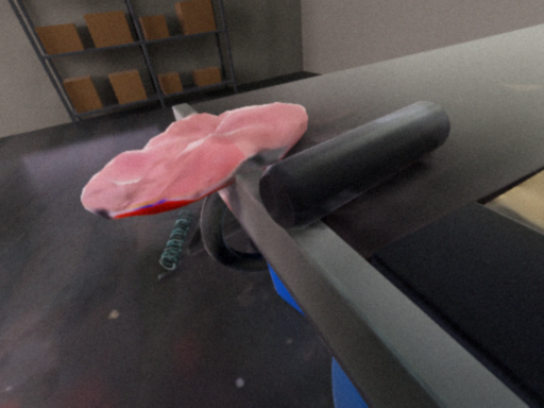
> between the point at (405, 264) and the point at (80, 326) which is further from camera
the point at (80, 326)
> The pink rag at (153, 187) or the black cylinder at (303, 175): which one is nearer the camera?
the black cylinder
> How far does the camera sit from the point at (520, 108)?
about 0.257 m
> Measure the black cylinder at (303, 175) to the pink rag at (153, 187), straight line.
about 0.110 m
